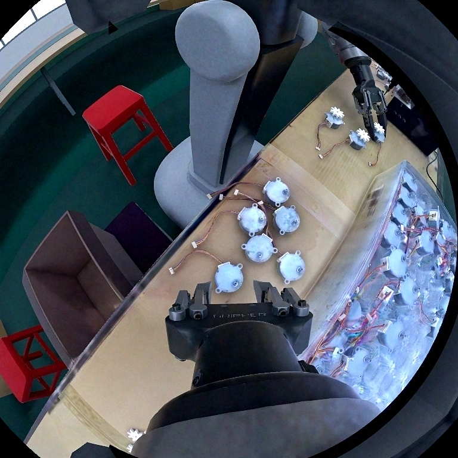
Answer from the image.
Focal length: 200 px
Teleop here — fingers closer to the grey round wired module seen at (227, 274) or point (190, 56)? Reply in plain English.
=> Between the grey round wired module seen at (227, 274) and point (190, 56), the end effector is closest to the grey round wired module seen at (227, 274).
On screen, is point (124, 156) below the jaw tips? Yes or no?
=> No.
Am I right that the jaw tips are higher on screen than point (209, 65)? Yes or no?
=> No.
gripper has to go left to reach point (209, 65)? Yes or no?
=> Yes.
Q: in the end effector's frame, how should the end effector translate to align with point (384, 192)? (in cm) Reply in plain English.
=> You point straight at point (384, 192) after moving 24.9 cm right and 11.9 cm up.
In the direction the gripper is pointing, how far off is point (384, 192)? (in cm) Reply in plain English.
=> The approach depth from the fingertips to point (384, 192) is about 2.7 cm.
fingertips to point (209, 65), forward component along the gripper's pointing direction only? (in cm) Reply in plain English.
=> Projected onto the approach axis, the distance from the fingertips to point (209, 65) comes to 1.6 cm.
